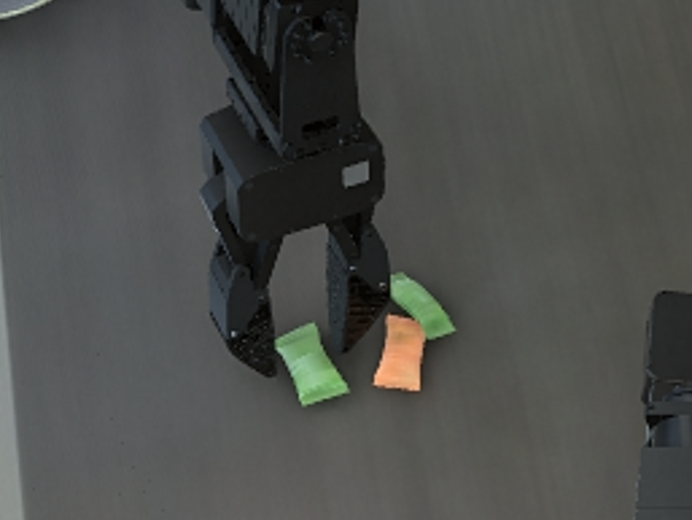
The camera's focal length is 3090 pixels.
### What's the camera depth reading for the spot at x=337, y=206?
Approximately 1.57 meters.

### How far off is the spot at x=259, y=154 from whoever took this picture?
Somewhere near 1.54 meters.

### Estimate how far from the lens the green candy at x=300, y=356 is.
That's 1.68 meters.

